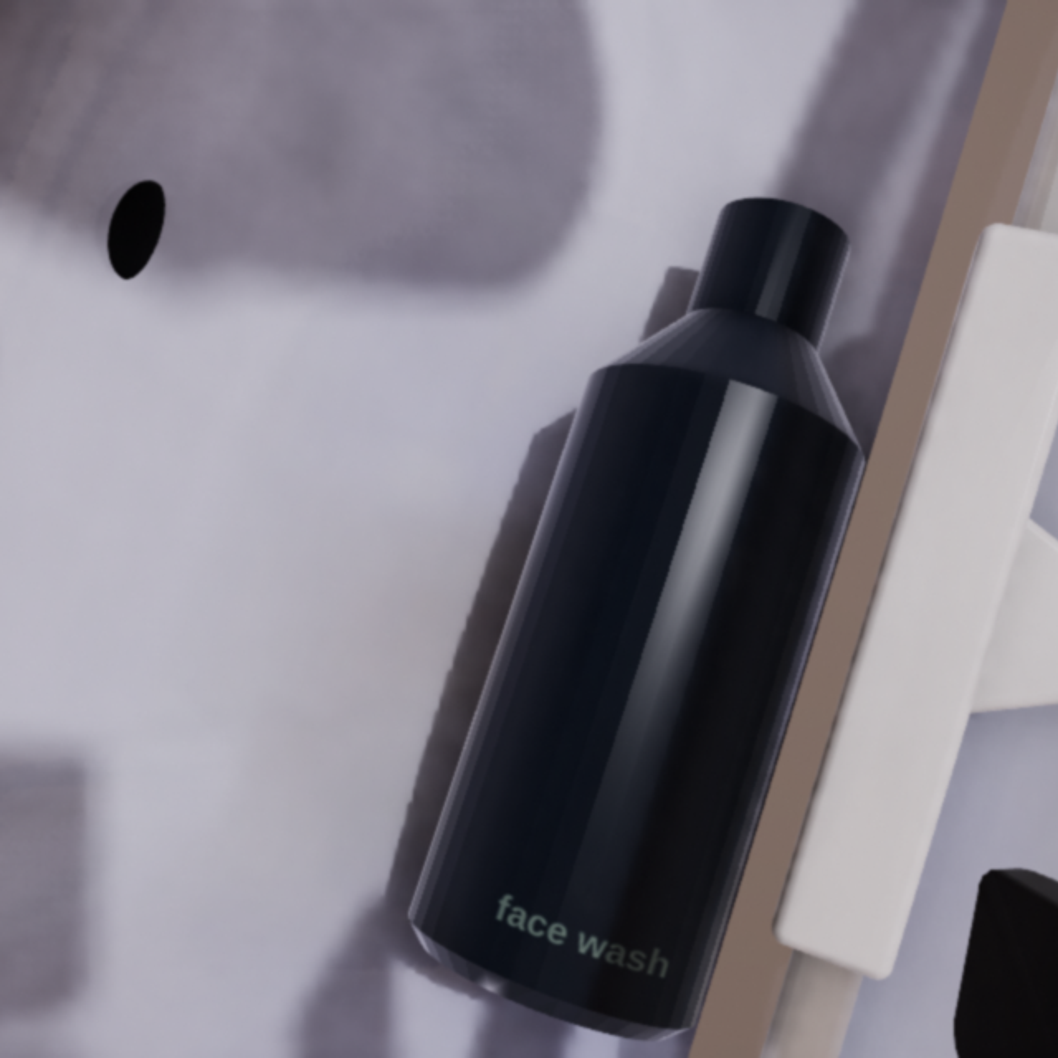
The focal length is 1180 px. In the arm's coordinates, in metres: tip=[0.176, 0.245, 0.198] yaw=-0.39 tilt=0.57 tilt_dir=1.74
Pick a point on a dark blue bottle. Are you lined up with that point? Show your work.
Dark blue bottle: at (734, 572)
Spot straight below the gripper: (679, 774)
Gap right in the image ~ 0.010 m
Gap up in the image ~ 0.036 m
Image right, in the arm's axes = (cos(yaw), sin(yaw)) = (cos(-0.39), sin(-0.39)) = (0.925, -0.380)
Image up, in the arm's axes = (-sin(yaw), cos(yaw)) = (0.380, 0.925)
Move = gap right * image right + gap up * image up = 0.010 * (0.925, -0.380) + 0.036 * (0.380, 0.925) = (0.023, 0.029) m
New position = tip + move = (0.176, 0.245) + (0.023, 0.029) = (0.199, 0.274) m
Length of the move = sqrt(0.023**2 + 0.029**2) = 0.037 m
Lined up (within 0.02 m)? 0.037 >= 0.02, so no
